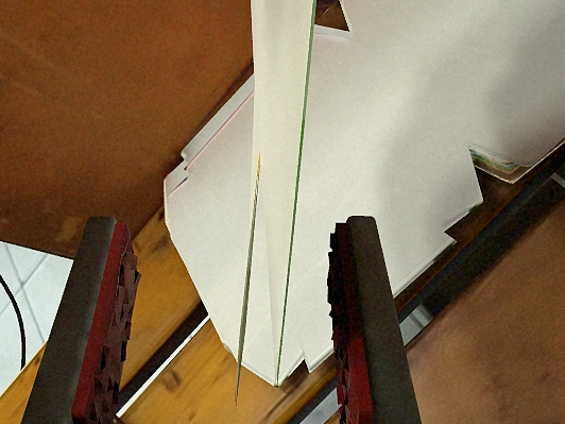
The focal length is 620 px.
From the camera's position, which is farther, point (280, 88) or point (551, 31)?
point (551, 31)

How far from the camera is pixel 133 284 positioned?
121 millimetres

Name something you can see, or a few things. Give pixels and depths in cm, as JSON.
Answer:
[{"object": "flattened white carton", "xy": [190, 153], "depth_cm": 45.3}, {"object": "box", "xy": [290, 37], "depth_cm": 6.9}]

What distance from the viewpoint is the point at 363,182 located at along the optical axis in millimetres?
361

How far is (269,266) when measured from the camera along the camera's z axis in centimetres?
10.8

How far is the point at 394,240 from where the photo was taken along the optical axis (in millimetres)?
339

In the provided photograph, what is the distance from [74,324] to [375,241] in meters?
0.054

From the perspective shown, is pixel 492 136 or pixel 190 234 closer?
pixel 492 136

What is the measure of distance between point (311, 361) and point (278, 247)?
0.270 m

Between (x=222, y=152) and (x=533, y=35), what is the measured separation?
8.15 inches

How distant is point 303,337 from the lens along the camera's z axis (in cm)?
35.5

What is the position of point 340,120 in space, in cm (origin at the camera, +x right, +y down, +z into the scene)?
(3.5, -5.6, 38.2)

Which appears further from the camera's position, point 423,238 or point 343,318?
point 423,238

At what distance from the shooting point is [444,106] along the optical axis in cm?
34.4

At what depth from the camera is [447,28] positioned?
0.356 m

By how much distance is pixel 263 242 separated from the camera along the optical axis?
0.390 metres

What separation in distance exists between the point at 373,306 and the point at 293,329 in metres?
0.263

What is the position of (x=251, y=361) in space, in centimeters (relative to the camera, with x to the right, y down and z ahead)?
(-1.9, 9.0, 37.1)
